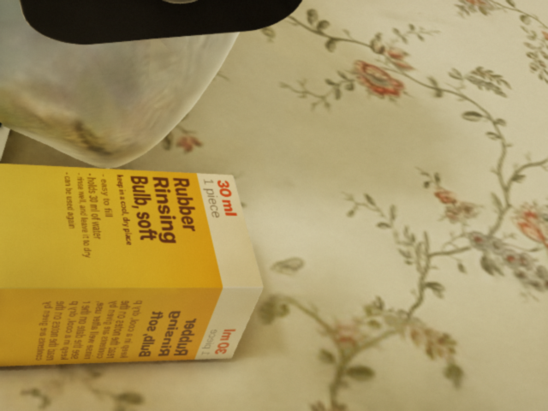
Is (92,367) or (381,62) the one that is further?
(381,62)

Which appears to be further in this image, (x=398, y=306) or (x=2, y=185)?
(x=398, y=306)

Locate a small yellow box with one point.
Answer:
(70, 264)

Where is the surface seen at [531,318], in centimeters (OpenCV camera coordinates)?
(10.3, 4.5, 32.8)

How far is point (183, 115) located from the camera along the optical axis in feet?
0.94

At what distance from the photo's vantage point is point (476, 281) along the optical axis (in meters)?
0.34

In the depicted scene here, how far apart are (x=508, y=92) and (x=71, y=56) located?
266mm

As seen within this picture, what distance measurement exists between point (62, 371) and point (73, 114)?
78mm

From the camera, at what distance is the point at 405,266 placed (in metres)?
0.33

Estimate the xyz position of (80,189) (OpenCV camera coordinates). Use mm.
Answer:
(-59, -5, 251)

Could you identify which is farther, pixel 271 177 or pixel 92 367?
pixel 271 177

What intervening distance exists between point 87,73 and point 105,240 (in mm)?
49

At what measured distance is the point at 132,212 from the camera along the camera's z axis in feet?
0.82

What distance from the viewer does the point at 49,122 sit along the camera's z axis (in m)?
0.25

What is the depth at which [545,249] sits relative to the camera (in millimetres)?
358

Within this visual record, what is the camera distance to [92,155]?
27.4 centimetres

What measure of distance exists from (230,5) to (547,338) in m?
0.29

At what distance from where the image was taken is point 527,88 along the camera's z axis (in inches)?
17.23
